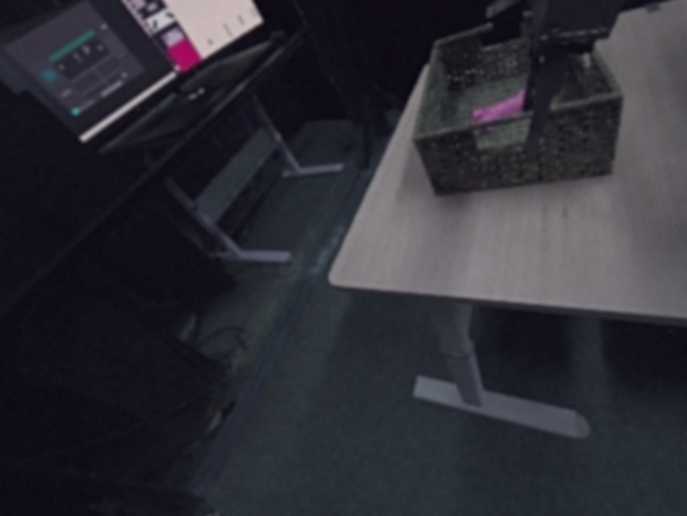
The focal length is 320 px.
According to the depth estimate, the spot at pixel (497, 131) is 0.59 metres from the camera.
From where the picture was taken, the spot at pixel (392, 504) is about 0.80 metres away.
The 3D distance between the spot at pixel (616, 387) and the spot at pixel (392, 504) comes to 0.64 metres.
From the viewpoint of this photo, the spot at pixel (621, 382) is 0.76 metres away.
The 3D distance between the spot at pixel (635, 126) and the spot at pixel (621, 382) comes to 0.65 metres.
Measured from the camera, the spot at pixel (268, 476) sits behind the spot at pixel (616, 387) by 0.22 metres.
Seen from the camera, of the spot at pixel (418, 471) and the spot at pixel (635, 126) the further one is the spot at pixel (418, 471).
